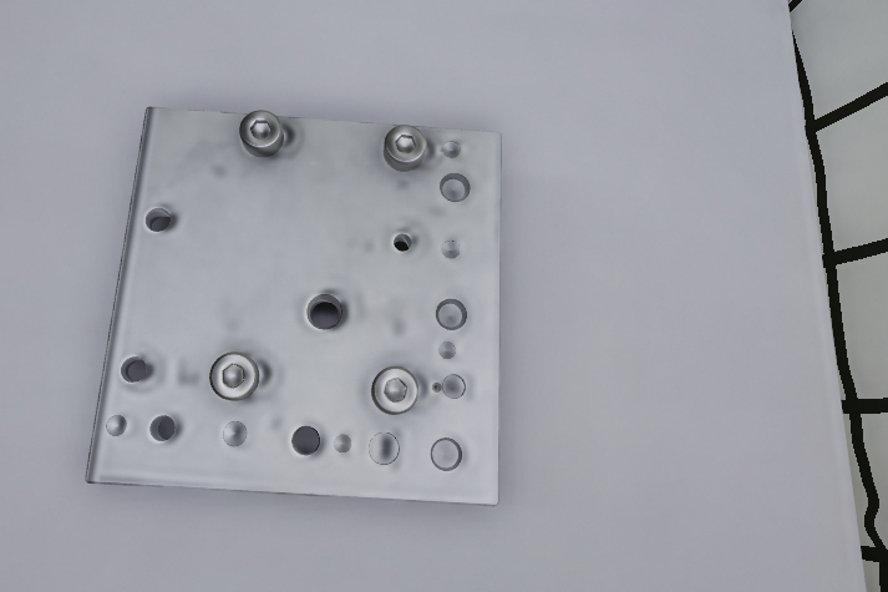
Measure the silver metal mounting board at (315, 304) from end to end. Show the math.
Physical span ≈ 11.6 cm
Edges: (115, 293), (500, 315)
Span in pixels = sqrt((500 - 115)^2 + (315 - 293)^2) = 386 px
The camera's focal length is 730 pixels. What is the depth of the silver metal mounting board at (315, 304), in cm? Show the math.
Distance = focal length * physical span / span in pixels = 730 * 11.6 / 386 = 21.9 cm
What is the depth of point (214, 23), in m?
0.286
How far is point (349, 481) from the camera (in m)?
0.206
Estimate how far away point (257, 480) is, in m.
0.205
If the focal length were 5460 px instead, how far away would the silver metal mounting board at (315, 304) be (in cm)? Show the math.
Distance = focal length * physical span / span in pixels = 5460 * 11.6 / 386 = 164.1 cm
